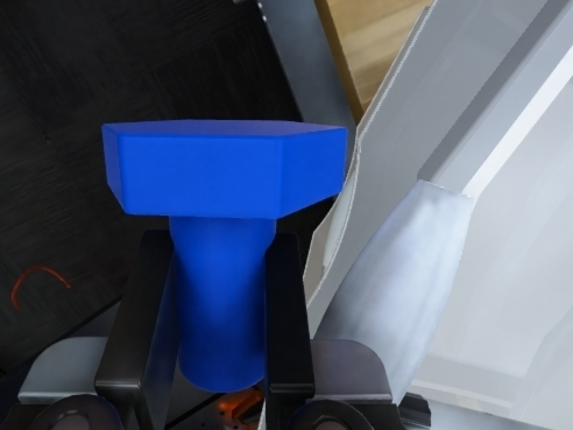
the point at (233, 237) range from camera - 7.7 centimeters
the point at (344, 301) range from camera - 8.8 centimeters
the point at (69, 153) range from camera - 100.9 centimeters
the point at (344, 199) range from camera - 25.1 centimeters
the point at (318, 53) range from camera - 96.9 centimeters
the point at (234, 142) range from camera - 6.1 centimeters
